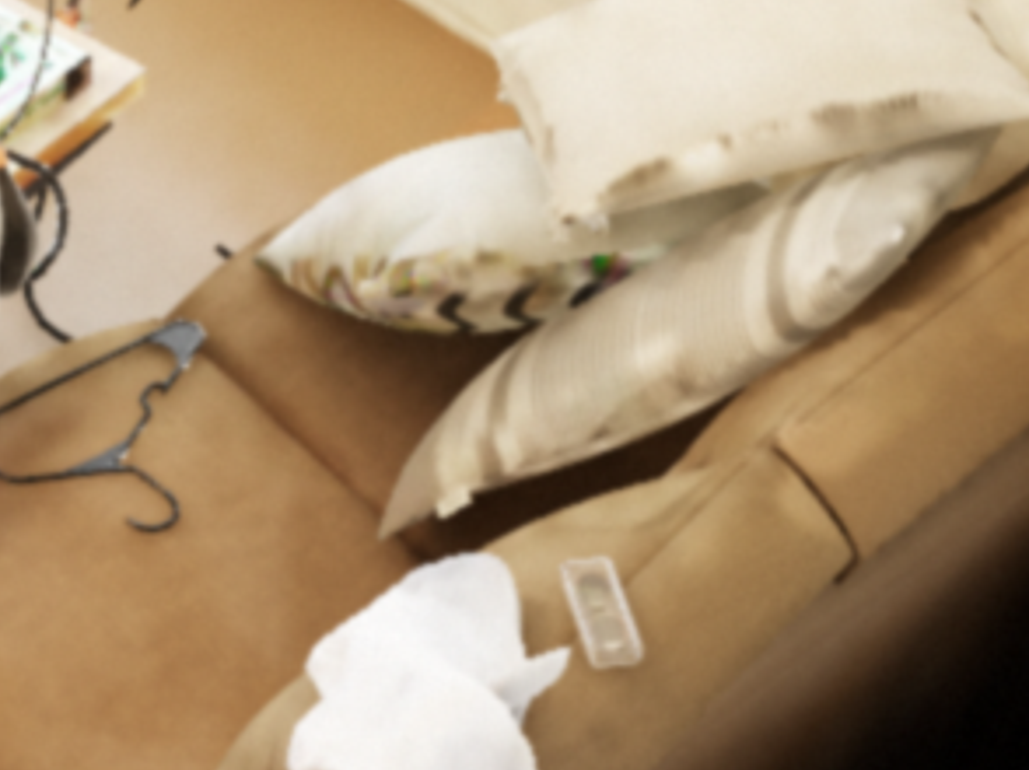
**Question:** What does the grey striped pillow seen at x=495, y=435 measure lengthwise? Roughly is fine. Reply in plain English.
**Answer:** The object referred to as the grey striped pillow seen at x=495, y=435 is roughly 0.7 metres long.

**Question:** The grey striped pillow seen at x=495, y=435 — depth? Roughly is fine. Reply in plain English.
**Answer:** The grey striped pillow seen at x=495, y=435 is at a depth of 3.9 metres.

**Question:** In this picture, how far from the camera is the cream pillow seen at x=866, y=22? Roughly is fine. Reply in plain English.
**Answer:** From where the picture was taken, the cream pillow seen at x=866, y=22 is about 3.8 metres away.

